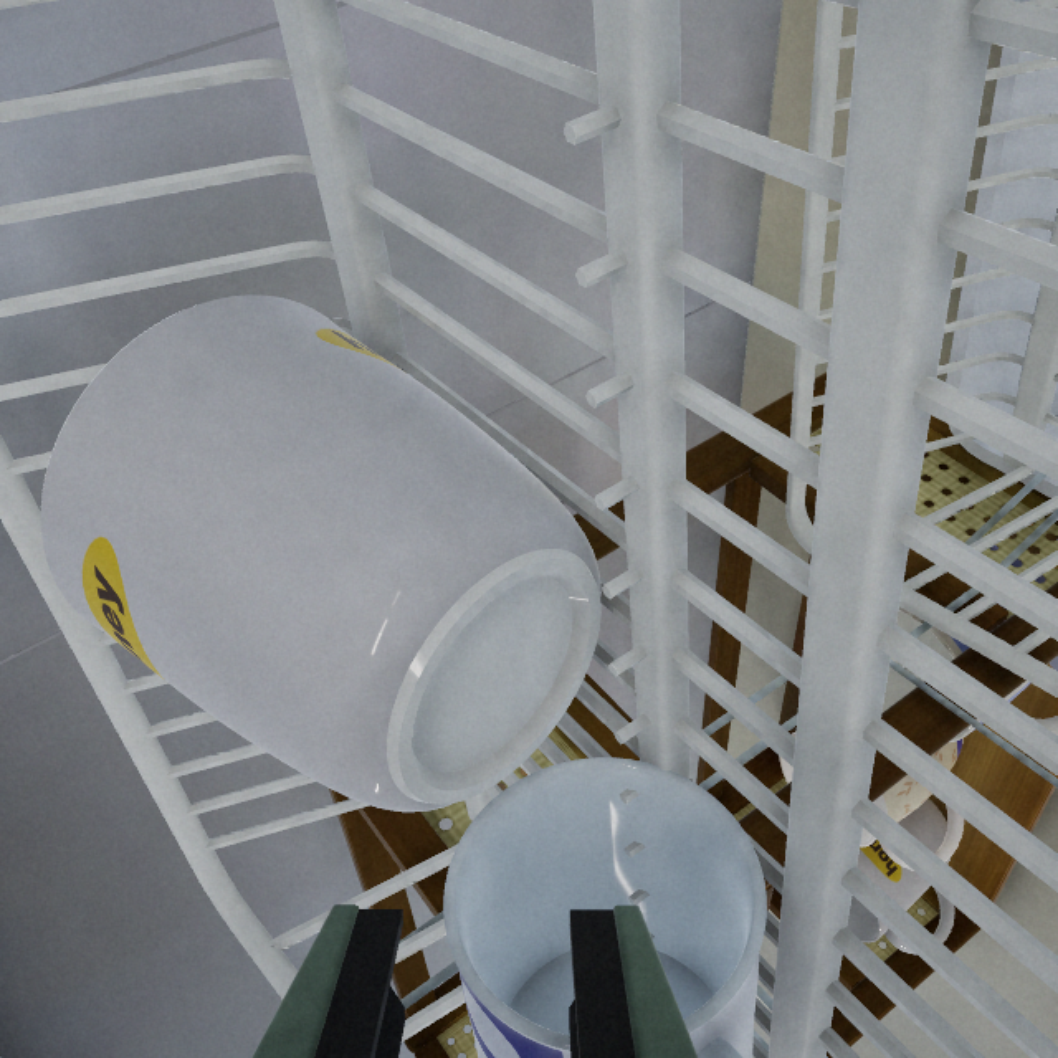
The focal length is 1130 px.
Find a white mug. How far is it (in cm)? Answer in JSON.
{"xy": [214, 519], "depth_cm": 20.2}
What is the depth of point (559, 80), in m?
0.162
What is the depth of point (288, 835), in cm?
73.9
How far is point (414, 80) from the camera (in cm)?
48.0
